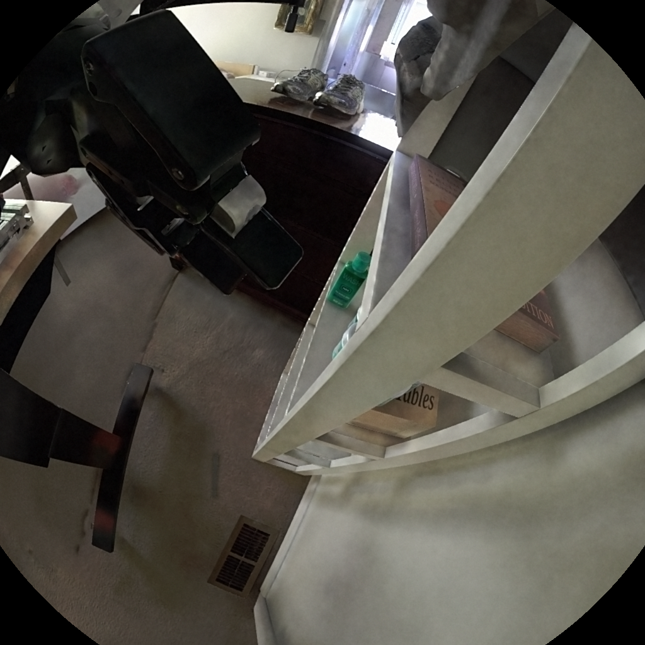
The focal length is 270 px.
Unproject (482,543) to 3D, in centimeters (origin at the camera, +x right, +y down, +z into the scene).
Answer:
(14.1, 19.5, 15.1)

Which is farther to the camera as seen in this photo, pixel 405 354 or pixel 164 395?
pixel 164 395

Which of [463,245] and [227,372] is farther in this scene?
[227,372]

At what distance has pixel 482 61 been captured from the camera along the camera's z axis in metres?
0.06

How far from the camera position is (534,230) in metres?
0.06

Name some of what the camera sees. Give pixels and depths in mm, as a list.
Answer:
- green bottle (353, 279): 379 mm
- sneaker (349, 95): 539 mm

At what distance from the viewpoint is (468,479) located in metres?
0.22

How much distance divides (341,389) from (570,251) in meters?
0.15

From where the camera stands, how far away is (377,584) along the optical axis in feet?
0.74

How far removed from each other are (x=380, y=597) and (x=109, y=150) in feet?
1.46

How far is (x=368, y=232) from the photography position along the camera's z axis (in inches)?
16.65

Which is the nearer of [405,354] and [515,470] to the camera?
[405,354]

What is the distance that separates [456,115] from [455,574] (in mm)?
518

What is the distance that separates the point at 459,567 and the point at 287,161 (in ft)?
2.64

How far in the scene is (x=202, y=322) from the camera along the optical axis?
1.01m

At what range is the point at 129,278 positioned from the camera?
3.300ft

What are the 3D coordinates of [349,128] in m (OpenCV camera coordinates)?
(0.063, -0.448, 0.509)

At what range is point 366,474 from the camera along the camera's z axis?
0.47 meters
